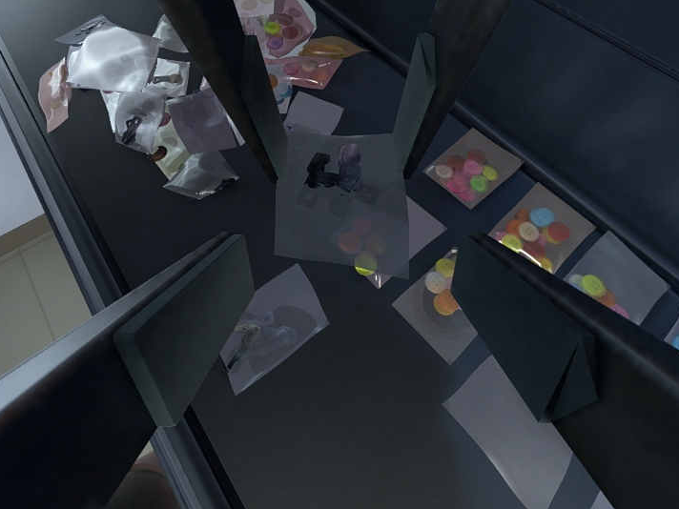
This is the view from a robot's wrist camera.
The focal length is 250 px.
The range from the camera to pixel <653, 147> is 14.1 centimetres.
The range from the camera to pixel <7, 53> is 25.7 centimetres.
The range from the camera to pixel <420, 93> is 7.1 centimetres.
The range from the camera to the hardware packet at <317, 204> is 9.6 centimetres.
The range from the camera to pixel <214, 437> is 14.2 centimetres.
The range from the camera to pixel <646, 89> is 13.0 centimetres.
